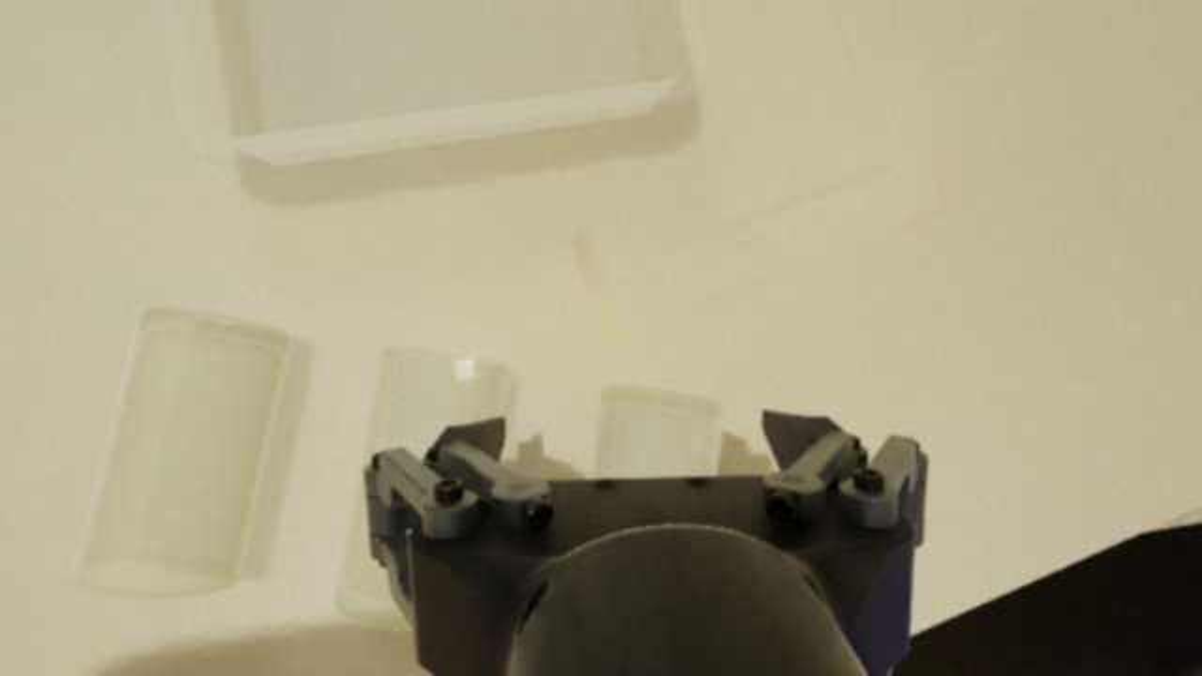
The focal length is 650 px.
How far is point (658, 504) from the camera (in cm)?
12.9
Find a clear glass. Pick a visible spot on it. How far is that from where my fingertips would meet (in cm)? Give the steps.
Where the fingertips would meet: pixel (631, 416), depth ≈ 23.5 cm
Clear glass: pixel (203, 389), depth ≈ 27.2 cm
Forward = object depth - fingertip depth = 27.2 - 23.5 = 3.7 cm
Right of the fingertips ≈ -17.8 cm
Down from the fingertips ≈ -0.7 cm
Distance = √(forward² + right² + down²) = √(3.7² + (-17.8)² + (-0.7)²) = 18.2 cm
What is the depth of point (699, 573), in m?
0.078
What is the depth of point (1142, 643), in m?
0.593
